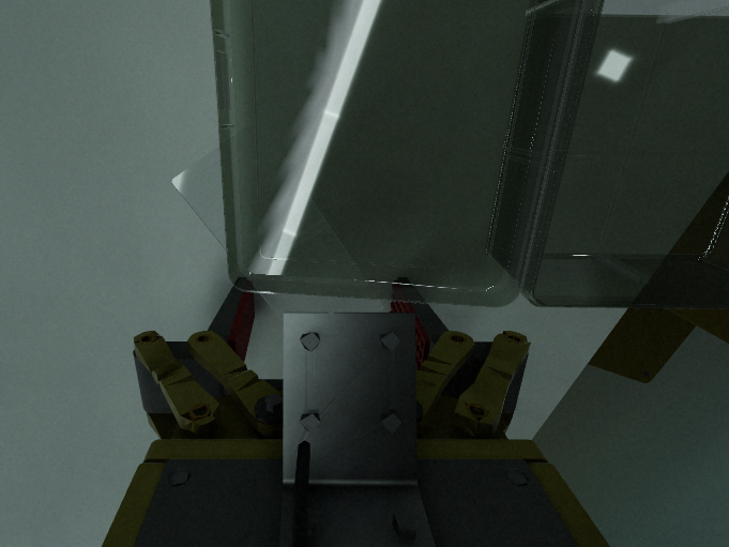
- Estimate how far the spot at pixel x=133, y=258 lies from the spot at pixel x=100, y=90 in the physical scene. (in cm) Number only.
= 7.7
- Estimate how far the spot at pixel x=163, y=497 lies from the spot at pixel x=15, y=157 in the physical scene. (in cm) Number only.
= 17.2
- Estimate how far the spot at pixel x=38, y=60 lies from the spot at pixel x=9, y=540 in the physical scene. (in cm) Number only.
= 30.8
